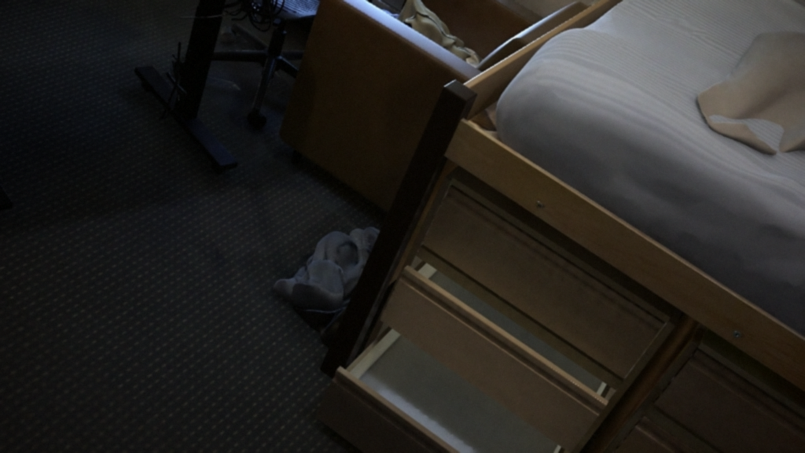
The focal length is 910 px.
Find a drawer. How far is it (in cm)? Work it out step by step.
Position in the image: (628, 333)
Edges: (435, 215), (644, 350)
Size in the image = √((644 − 435)² + (350 − 215)²) = 249 px
Real size ≈ 60.8 cm
Depth = focal length × real size / size in the image = 910 × 60.8 / 249 = 222.2 cm
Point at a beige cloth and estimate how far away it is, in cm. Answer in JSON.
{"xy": [759, 92], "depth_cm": 212.5}
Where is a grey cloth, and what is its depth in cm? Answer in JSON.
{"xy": [323, 273], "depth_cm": 280.1}
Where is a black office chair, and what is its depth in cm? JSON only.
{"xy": [275, 59], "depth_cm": 360.0}
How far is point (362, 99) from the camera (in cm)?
304.7
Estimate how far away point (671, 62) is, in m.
2.18
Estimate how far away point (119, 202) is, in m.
2.90
